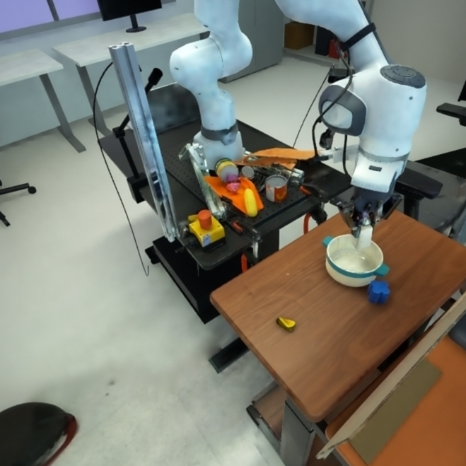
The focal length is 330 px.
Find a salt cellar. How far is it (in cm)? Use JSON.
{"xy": [364, 238], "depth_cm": 74.6}
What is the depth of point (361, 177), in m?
0.579
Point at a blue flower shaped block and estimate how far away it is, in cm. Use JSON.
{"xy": [381, 292], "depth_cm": 71.8}
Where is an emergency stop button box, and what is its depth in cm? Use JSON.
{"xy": [212, 237], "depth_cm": 90.2}
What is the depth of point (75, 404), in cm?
135.7
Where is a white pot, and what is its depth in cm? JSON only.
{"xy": [369, 264], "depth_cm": 82.2}
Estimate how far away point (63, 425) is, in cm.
125.8
